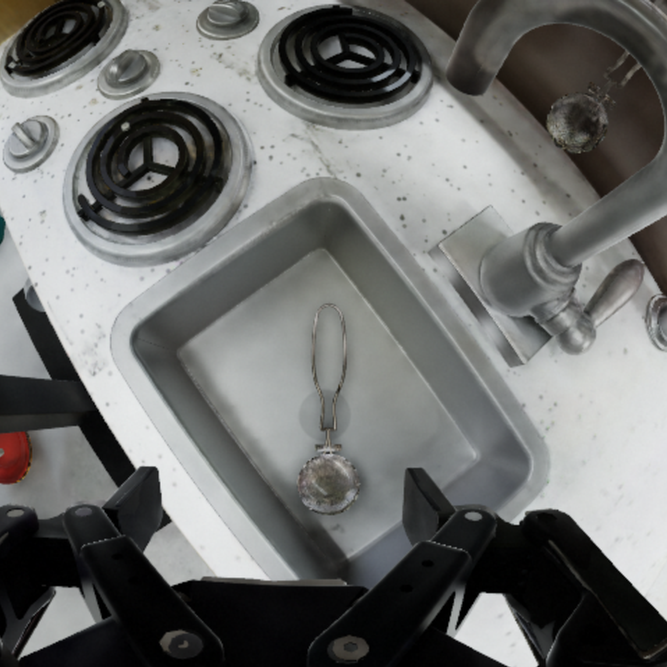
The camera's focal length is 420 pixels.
(1) Relative to the hand, does the tap lever at 611,290 fall on the left or right?
Solution: right
(2) Relative to the hand, does the spot at 620,155 fall on the left or right?
Solution: right
(3) Relative to the hand, does the hob knob at 24,145 fall on the left or right?
Solution: left
